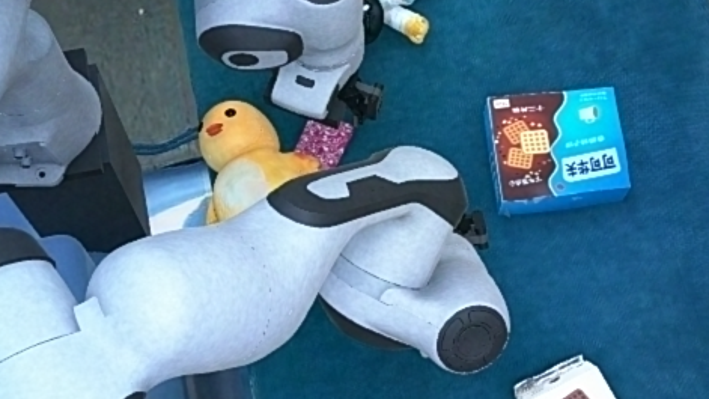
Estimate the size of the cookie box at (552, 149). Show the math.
Physical span ≈ 17.1 cm
Opposite edges: (489, 158), (622, 140)
Span in pixels = √((622 - 489)² + (158 - 140)²) = 134 px
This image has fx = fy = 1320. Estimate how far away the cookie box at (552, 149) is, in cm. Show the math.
Depth = focal length × physical span / span in pixels = 1320 × 17.1 / 134 = 168.4 cm
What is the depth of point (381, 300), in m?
1.20
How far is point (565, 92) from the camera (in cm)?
169.8
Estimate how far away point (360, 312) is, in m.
1.20
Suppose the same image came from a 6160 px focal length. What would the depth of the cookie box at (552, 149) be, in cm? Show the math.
Depth = focal length × physical span / span in pixels = 6160 × 17.1 / 134 = 786.1 cm
